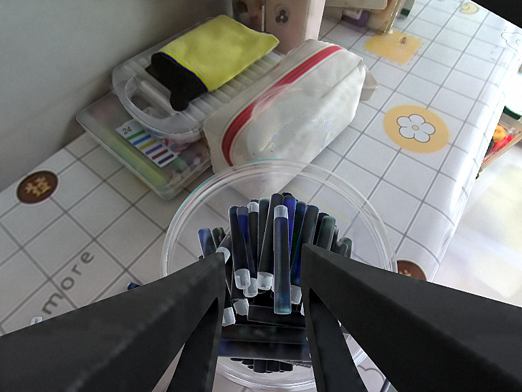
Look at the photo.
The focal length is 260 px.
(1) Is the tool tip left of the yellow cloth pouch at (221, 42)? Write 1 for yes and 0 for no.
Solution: 0
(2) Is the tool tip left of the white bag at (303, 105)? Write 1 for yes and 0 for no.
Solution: 1
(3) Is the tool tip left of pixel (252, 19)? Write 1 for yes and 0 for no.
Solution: 0
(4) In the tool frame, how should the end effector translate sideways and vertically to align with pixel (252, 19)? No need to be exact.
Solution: 1 cm left, then 17 cm up.
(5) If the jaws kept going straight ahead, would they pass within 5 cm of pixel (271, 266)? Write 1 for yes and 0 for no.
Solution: 1
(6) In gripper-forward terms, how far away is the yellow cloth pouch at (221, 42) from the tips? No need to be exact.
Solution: 27 cm forward.
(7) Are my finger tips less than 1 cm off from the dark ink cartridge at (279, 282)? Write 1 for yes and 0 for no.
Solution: 0
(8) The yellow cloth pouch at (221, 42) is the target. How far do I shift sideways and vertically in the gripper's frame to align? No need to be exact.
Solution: 5 cm left, then 12 cm up.
